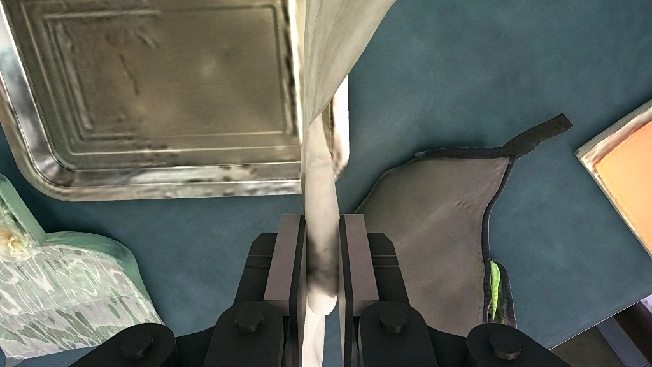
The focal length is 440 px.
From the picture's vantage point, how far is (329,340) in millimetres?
446

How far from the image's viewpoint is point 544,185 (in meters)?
0.367

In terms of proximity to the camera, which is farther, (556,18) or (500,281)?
(500,281)

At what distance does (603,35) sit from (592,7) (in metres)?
0.023

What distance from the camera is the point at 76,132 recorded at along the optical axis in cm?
34.7

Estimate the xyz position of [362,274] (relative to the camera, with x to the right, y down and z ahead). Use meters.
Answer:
(0.008, 0.019, 0.094)

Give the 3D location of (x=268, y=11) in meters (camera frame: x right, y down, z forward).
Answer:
(-0.040, -0.119, 0.306)

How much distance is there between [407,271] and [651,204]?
0.669 ft

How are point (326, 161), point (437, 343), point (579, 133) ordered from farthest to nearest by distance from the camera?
point (579, 133) > point (326, 161) > point (437, 343)

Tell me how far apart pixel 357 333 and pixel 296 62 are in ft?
0.872

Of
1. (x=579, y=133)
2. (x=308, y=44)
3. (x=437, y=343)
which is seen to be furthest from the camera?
(x=579, y=133)

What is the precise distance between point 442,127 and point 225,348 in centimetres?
30.0

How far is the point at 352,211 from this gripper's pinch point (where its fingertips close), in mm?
262

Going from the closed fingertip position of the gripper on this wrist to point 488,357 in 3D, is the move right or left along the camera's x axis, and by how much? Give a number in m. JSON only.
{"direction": "right", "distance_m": 0.028}

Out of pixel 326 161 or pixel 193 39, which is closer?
pixel 326 161

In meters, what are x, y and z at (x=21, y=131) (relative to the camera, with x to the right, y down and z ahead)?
(-0.230, -0.039, 0.336)

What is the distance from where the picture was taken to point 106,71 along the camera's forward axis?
0.326 meters

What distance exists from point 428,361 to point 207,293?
37.9cm

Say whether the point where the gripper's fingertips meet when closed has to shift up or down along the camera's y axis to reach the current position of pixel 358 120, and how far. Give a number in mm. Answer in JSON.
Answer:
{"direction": "up", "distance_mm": 68}

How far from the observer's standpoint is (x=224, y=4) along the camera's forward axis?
0.305 m

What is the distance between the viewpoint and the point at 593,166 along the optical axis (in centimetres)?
34.5

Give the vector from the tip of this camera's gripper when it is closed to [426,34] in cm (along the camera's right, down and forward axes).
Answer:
(7.3, -12.6, 19.7)

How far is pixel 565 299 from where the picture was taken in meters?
0.420

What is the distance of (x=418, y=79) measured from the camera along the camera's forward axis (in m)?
0.329

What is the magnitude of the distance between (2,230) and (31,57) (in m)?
0.130

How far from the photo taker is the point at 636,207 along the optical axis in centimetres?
36.1
